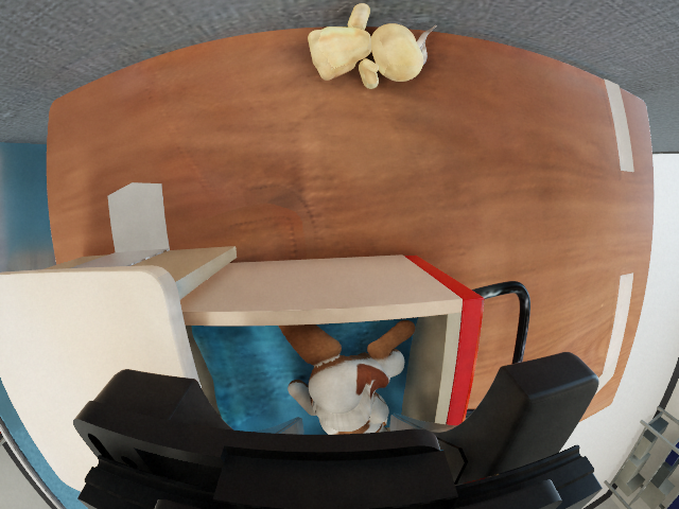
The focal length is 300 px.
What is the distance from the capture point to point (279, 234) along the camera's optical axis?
178mm

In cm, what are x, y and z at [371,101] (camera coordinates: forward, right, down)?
(16.6, 2.0, -9.5)

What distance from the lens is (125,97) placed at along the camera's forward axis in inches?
5.96

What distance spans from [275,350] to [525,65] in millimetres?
262

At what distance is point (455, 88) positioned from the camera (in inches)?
6.58

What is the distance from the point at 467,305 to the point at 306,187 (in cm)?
11.5

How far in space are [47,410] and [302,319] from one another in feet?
0.492

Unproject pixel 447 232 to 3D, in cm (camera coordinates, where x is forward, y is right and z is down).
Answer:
(18.5, 7.0, -1.4)

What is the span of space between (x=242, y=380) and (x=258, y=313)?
0.062m

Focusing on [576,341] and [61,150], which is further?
[576,341]

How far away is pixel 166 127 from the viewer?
16.0 centimetres

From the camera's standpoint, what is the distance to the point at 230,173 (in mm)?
169

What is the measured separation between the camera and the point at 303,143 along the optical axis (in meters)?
0.169

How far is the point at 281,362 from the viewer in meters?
0.139

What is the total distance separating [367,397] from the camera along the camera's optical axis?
120 mm

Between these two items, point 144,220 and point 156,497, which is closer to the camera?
point 156,497

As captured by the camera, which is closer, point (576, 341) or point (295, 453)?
point (295, 453)
